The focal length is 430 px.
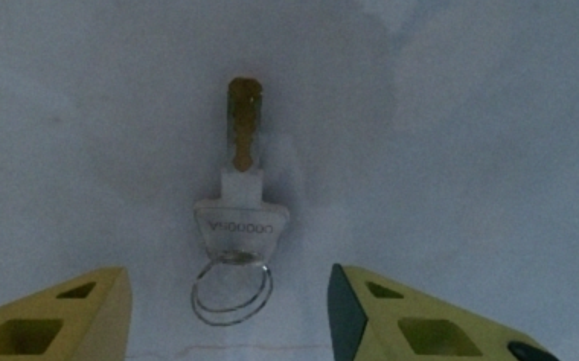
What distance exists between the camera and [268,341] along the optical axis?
14.6 centimetres

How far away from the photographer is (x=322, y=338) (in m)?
0.146

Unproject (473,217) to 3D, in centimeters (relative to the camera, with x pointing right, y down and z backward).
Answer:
(4.4, 0.9, -11.5)

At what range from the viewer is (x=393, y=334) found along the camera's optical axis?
2.91 inches

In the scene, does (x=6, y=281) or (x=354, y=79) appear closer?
(x=354, y=79)

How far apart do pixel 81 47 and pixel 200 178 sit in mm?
38

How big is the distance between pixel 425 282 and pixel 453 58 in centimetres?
6.9

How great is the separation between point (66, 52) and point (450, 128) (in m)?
0.079

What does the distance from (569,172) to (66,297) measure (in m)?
0.113

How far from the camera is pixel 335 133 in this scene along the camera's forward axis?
9.5 centimetres

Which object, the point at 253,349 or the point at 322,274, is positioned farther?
the point at 253,349

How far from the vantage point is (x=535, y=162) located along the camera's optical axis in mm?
105

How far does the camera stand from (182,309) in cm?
13.1

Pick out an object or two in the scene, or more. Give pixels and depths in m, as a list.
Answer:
- large key (253, 229): 0.106 m

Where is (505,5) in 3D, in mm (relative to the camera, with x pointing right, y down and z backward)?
(37, -31, -81)

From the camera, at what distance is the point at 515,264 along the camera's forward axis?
12.8cm

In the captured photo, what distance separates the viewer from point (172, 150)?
0.306 feet
